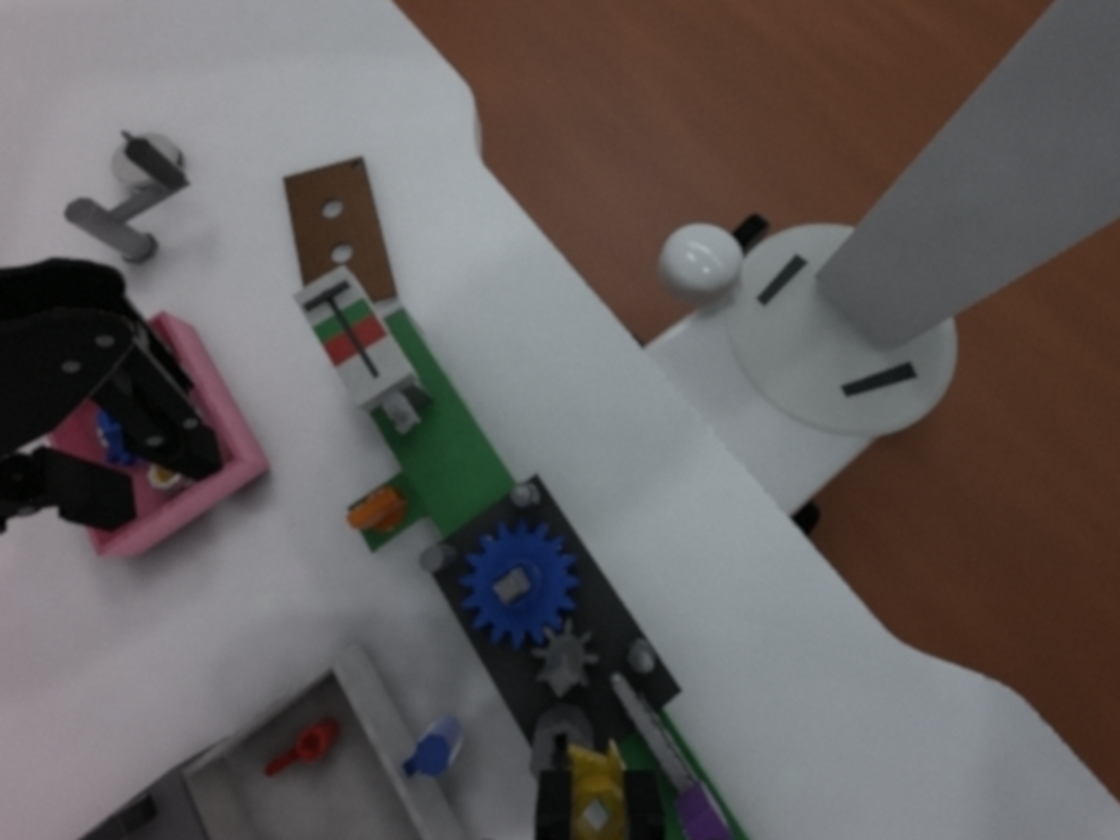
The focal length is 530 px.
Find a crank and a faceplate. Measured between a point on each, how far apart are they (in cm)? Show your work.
Crank: pixel (97, 218), depth ≈ 28.6 cm
Faceplate: pixel (379, 274), depth ≈ 31.3 cm
Gap in the image plane ≈ 14.5 cm
Depth gap = 31.3 − 28.6 = 2.7 cm
Straight-line distance = √(gap in the image plane² + depth gap²) = √(14.5² + 2.7²) = 14.7 cm
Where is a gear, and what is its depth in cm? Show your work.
Pixel: (539, 571)
Opposite edges: (474, 591), (567, 575)
Size in the image = √((567 − 474)² + (591 − 575)²) = 94 px
Real size ≈ 3.8 cm
Depth = focal length × real size ÷ size in the image = 530 × 3.8 ÷ 94 = 21.4 cm
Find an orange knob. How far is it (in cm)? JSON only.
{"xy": [381, 508], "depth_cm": 22.1}
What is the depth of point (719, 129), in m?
1.262
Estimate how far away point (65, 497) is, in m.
0.156
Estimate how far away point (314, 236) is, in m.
0.321
